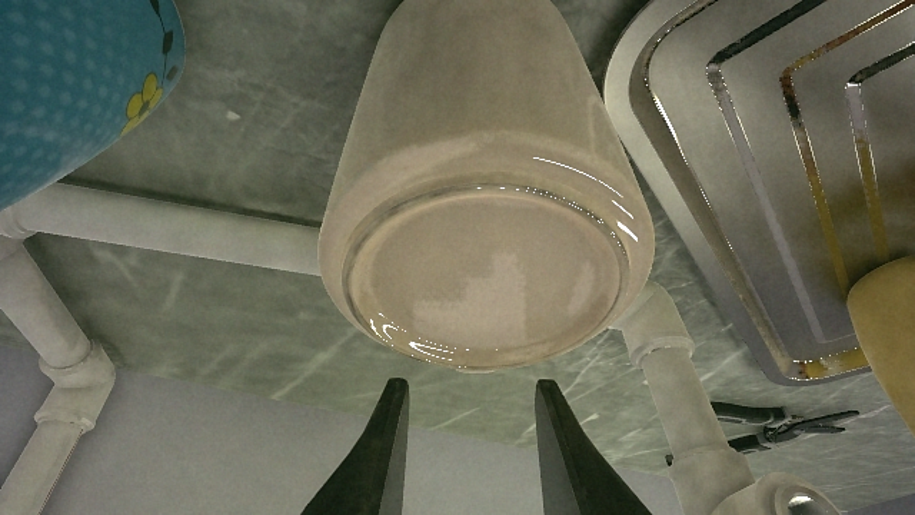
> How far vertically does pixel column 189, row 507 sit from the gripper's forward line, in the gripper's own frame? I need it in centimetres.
Offset is 18.9cm down.
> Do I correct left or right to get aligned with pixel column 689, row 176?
Right, that's it.
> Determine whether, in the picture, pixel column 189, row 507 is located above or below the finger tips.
In the picture, pixel column 189, row 507 is below the finger tips.
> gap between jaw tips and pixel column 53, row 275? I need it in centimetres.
Distance is 29.2cm.
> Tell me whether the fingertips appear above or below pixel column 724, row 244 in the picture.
The fingertips appear below pixel column 724, row 244 in the picture.
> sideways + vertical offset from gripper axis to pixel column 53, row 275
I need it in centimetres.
The gripper should go 25.8cm left and 1.3cm down.
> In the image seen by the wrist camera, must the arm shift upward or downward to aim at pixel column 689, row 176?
Camera frame says up.
